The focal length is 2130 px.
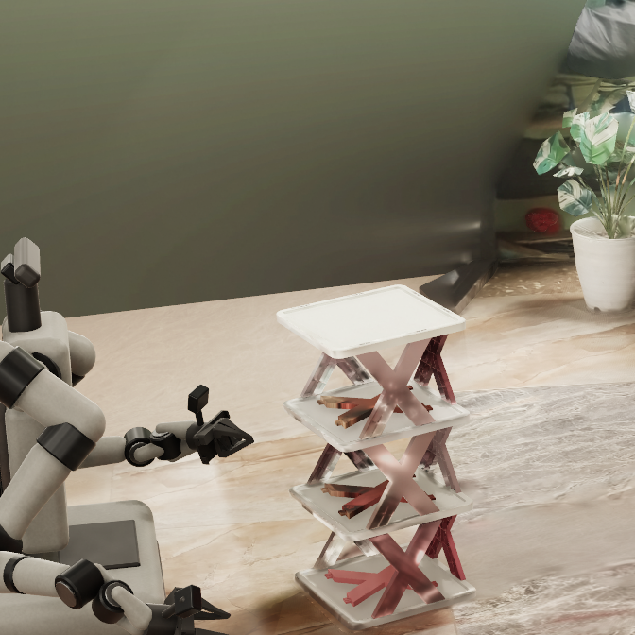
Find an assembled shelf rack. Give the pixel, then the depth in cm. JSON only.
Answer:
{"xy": [397, 323], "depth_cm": 397.5}

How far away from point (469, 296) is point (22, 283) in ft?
7.269

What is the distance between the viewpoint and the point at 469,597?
4129 millimetres

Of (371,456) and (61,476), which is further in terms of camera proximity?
(371,456)

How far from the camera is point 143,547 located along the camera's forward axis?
3.986m

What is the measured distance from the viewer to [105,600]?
11.190 ft

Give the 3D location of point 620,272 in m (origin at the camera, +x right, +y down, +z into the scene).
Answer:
(0.793, -0.118, 5.588)

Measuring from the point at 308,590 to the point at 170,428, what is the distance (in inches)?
16.39

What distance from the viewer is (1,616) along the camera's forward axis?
3764 mm

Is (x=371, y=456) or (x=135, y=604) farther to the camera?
(x=371, y=456)

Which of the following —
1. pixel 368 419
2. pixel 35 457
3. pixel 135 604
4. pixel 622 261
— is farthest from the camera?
pixel 622 261

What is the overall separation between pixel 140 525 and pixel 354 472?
45.0 cm

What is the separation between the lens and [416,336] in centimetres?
391.1

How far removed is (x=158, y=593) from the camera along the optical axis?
382.2 centimetres

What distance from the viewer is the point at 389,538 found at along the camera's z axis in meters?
4.006

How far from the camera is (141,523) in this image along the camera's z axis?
4089 mm

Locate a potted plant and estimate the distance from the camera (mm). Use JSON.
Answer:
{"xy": [607, 283], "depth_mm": 5605}

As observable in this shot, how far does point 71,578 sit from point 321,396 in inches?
33.56

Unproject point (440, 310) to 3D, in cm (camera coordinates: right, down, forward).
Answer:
(23.2, -1.3, 401.9)
